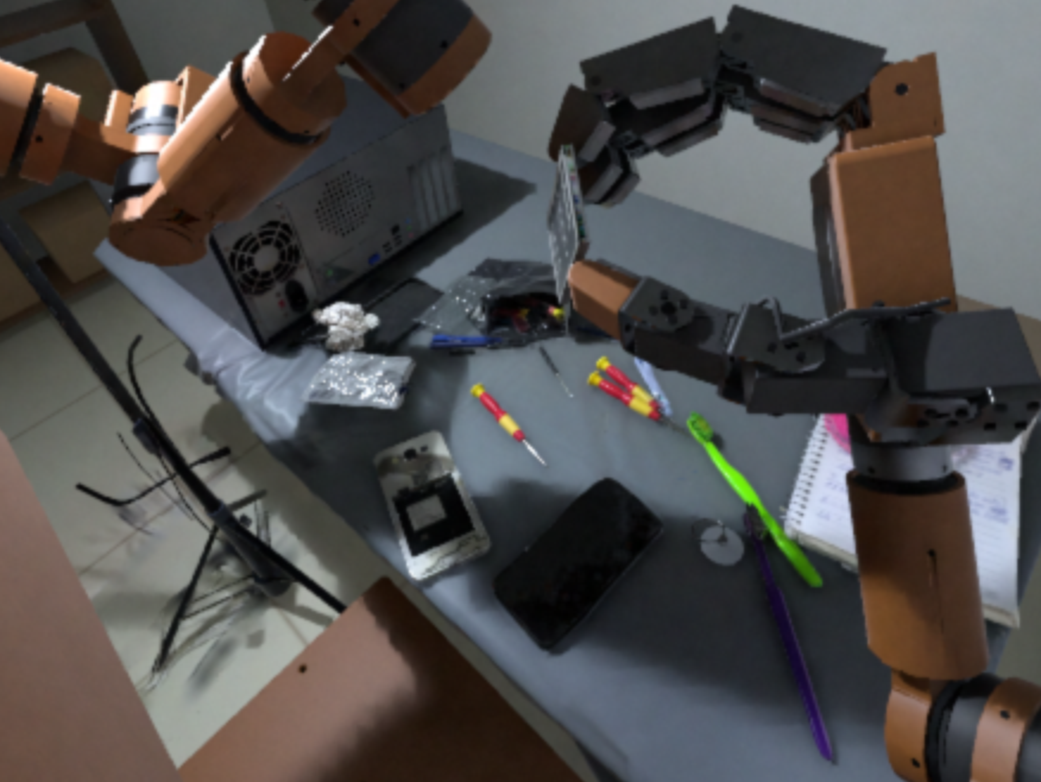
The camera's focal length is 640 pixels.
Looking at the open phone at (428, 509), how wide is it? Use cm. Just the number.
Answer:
7.2
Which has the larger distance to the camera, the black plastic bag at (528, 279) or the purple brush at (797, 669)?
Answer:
black plastic bag
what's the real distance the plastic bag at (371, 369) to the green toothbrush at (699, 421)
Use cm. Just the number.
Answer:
35.3
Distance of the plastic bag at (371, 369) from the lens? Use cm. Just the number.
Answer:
72.0
